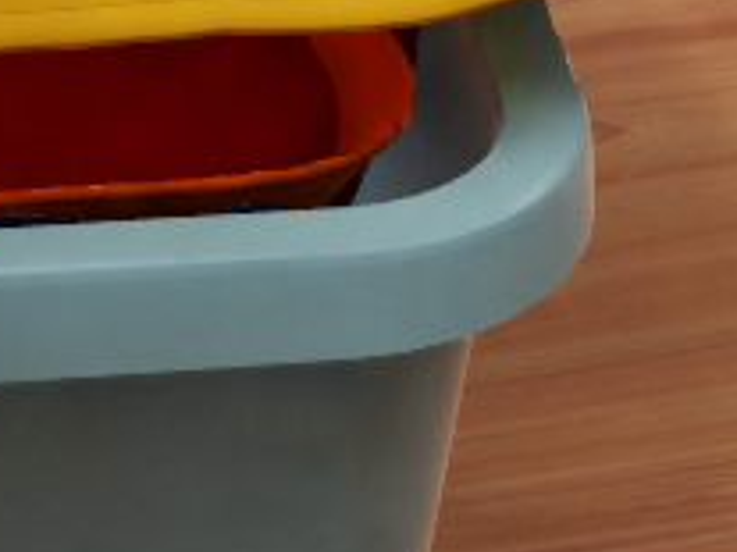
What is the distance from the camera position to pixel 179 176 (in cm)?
55.1

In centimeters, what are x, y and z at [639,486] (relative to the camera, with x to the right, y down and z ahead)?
(4.4, 3.4, 73.5)

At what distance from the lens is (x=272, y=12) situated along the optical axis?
19.98 inches

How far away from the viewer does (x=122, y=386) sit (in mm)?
537

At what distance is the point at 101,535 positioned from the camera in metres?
0.552

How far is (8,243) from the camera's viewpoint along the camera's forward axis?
517mm

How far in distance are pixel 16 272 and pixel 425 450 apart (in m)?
0.069

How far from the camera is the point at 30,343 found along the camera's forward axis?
0.517m

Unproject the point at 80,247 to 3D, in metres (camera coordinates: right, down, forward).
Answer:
(-0.033, -0.003, 0.517)

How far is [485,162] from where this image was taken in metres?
0.536

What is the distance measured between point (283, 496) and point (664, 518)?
186mm

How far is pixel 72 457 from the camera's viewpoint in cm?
54.3

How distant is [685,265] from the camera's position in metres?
0.792

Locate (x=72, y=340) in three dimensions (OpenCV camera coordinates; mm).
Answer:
(-34, 7, 517)
